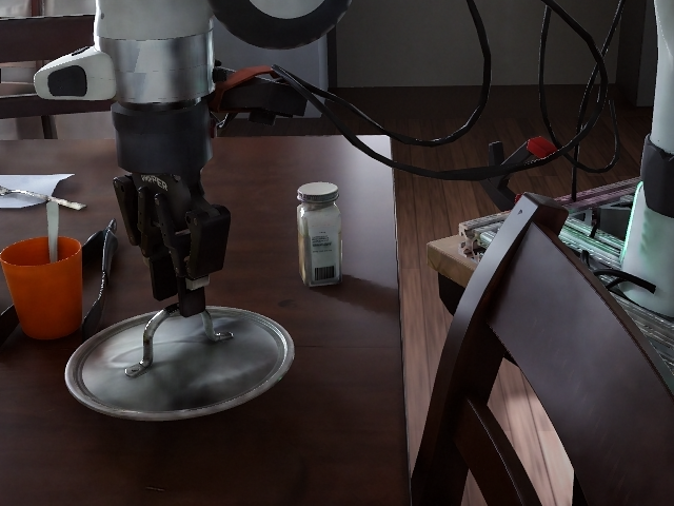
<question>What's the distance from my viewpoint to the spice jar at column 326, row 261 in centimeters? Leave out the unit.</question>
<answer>102.5</answer>
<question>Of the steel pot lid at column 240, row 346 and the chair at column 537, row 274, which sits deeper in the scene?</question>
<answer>steel pot lid</answer>
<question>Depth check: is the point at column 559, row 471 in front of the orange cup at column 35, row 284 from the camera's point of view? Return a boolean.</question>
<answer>False</answer>
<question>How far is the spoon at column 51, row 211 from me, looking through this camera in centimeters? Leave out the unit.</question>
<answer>95.6</answer>
